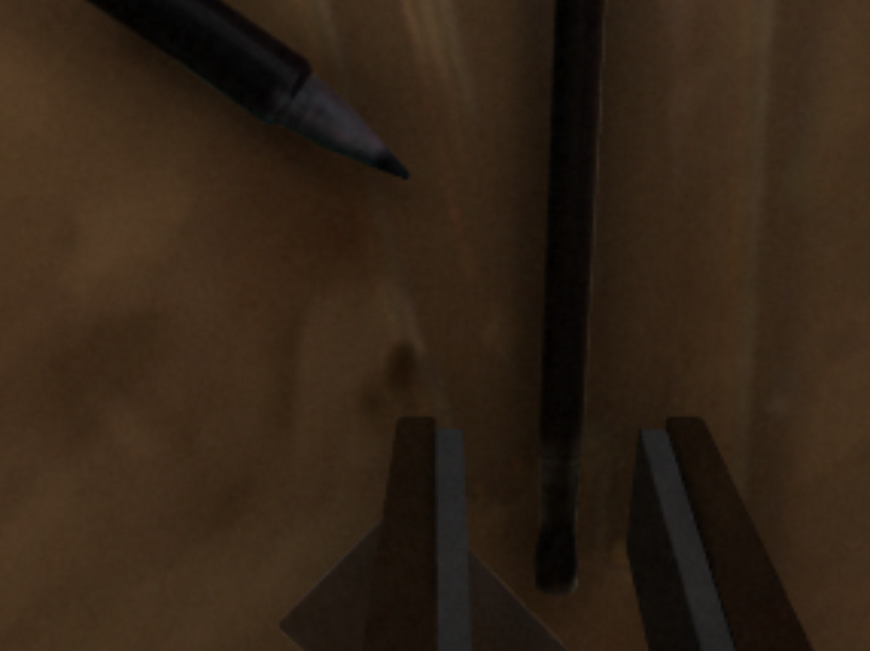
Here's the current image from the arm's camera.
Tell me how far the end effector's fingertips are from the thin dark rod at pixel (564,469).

0.9 cm

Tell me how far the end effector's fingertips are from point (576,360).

1.6 cm

